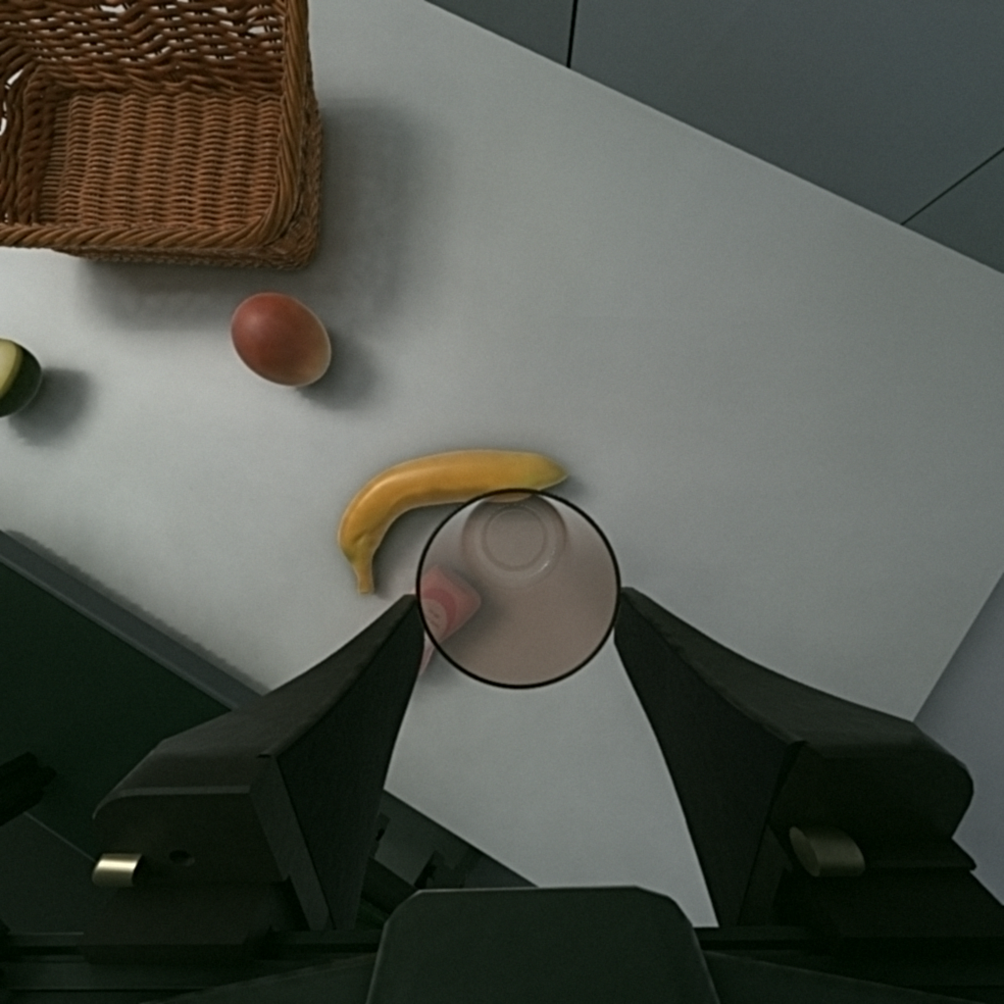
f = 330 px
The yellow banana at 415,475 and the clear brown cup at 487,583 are 0.096 metres apart.
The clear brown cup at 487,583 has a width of 0.072 metres.
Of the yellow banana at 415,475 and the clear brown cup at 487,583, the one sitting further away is the yellow banana.
